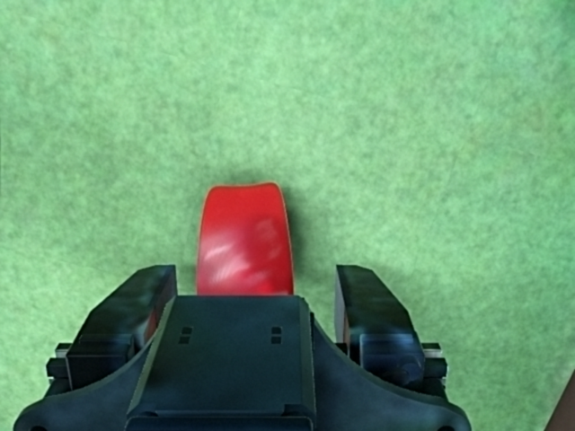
<question>What's the distance to the surface at (279, 40) from the camera position?
A: 1.36 m B: 0.36 m C: 0.70 m D: 0.18 m</question>
<answer>D</answer>
<question>Measure the straight-line distance from the surface at (30, 393) to the surface at (193, 19).
A: 0.03 m B: 0.07 m C: 0.15 m D: 0.32 m</question>
<answer>C</answer>
<question>So how far is the surface at (340, 174) from the surface at (269, 206) (m)?</question>
<answer>0.03 m</answer>
<question>Tell me: the surface at (30, 393) or the surface at (193, 19), which is nearer the camera?
A: the surface at (193, 19) B: the surface at (30, 393)</question>
<answer>A</answer>
<question>What depth does the camera see the surface at (213, 146) at?
A: 0.19 m B: 0.60 m C: 0.11 m D: 0.34 m</question>
<answer>A</answer>
<question>Find the distance between the surface at (213, 146) and the surface at (279, 40).
A: 0.04 m B: 0.06 m</question>
<answer>A</answer>
<question>How much distance separates the camera from the surface at (525, 248)?
A: 0.09 m B: 0.21 m C: 0.14 m</question>
<answer>B</answer>
